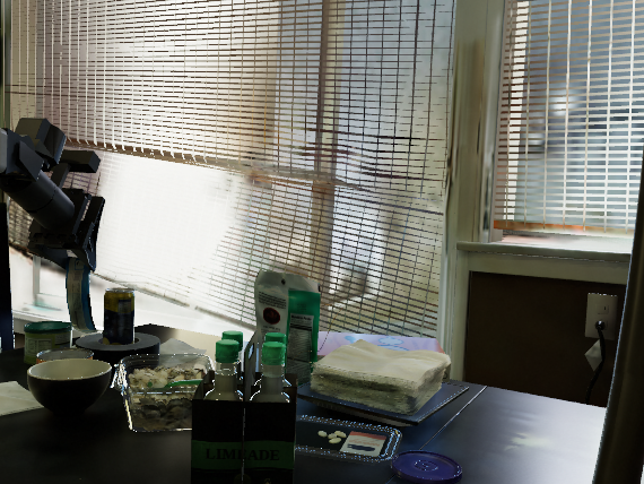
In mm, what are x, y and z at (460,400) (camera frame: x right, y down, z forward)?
(241, 277, 1038)

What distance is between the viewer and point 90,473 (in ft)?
2.250

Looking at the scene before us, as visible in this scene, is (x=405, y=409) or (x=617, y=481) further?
(x=405, y=409)

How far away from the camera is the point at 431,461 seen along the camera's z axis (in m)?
0.754

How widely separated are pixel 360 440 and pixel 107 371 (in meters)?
0.379

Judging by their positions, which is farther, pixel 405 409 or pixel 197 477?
pixel 405 409

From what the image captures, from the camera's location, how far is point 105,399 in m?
0.941

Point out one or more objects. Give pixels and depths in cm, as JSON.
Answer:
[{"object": "bowl", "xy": [83, 379], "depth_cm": 82.7}, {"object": "dark tray", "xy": [376, 416], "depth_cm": 83.9}, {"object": "bottle carrier", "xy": [252, 443], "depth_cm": 63.7}, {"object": "purple round lid", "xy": [425, 469], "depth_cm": 72.9}]

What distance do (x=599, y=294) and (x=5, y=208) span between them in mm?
1561

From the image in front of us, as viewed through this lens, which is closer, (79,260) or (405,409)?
(405,409)

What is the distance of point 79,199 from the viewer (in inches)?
36.37

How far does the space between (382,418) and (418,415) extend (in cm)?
5.1

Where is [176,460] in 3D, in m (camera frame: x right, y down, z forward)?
(-0.179, 0.270, 0.732)

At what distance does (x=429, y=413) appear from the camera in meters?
0.842

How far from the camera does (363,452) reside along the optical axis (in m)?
0.777

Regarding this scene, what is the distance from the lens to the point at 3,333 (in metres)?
1.518

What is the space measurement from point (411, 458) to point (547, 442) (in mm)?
234

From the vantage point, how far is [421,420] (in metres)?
0.815
